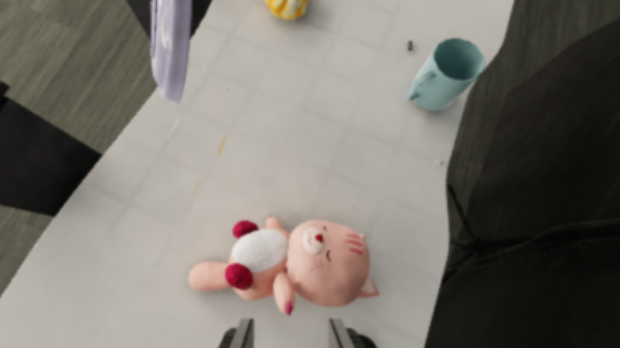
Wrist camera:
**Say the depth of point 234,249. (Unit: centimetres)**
40 cm

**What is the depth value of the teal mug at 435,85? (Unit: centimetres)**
49 cm

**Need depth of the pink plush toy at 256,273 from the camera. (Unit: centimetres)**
38 cm

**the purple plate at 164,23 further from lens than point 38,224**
no

